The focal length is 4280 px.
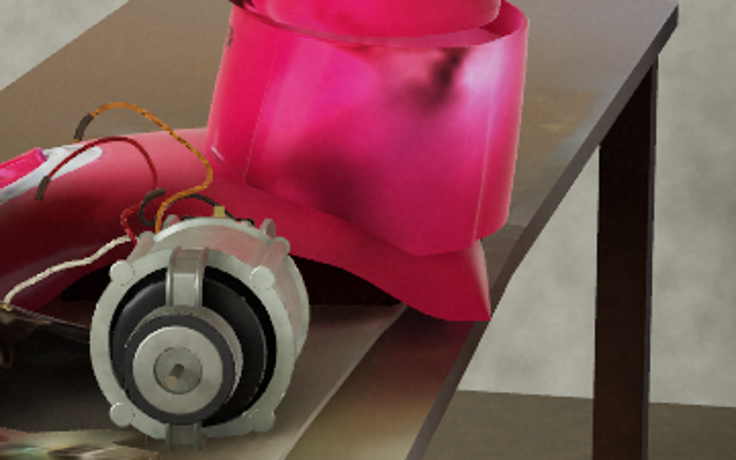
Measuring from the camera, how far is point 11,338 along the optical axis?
218.0 cm

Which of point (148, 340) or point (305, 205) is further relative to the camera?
point (305, 205)

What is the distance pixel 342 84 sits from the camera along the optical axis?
2.316 meters

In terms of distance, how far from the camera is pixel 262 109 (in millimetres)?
2334

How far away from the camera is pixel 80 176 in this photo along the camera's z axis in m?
2.363

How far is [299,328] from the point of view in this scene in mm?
2175

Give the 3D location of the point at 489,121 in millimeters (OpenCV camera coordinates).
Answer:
(67, -59, 2346)

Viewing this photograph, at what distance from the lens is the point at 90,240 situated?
231.7cm

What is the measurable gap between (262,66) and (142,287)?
0.831 ft

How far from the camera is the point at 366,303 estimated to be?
2378mm

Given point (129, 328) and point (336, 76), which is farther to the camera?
point (336, 76)

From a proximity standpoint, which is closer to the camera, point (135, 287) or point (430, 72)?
point (135, 287)

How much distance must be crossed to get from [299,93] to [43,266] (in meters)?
0.167

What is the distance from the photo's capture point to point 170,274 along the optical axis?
2.086 meters

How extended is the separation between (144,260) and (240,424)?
0.311 feet

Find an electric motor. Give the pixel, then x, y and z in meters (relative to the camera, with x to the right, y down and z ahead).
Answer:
(166,311), at (-0.098, 0.040, 2.080)

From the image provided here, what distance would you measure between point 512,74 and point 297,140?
12.8 centimetres

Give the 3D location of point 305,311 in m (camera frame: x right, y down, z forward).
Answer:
(-0.032, 0.042, 2.185)
